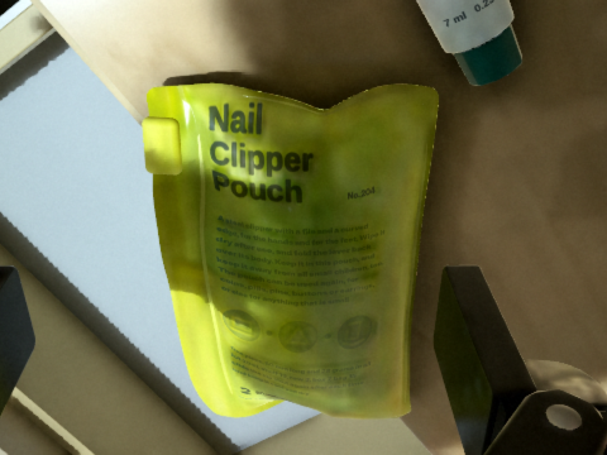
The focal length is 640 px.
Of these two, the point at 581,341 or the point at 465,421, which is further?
the point at 581,341

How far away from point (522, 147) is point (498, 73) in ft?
0.09

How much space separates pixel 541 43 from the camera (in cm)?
13.6

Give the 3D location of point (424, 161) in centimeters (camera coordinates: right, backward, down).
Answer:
(2.6, -13.8, -1.4)

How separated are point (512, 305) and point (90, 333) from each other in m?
0.34

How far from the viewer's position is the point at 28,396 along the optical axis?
36.3 centimetres

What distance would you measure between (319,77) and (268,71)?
0.036 feet

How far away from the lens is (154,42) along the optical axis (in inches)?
5.32

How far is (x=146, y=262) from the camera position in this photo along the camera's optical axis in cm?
41.2

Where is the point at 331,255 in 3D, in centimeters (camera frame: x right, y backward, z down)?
(0.6, -13.6, 0.6)

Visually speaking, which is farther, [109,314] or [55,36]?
[109,314]

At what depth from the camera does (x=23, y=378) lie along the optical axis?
0.37m

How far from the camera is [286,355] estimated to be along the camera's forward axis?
151mm

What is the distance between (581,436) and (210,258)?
87 mm

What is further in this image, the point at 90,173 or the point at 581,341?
the point at 90,173

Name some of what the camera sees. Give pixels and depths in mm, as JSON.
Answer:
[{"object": "yellow pouch", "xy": [331, 336], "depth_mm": 146}]

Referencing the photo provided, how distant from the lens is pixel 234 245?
141 millimetres

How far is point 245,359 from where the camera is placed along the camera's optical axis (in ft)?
0.52
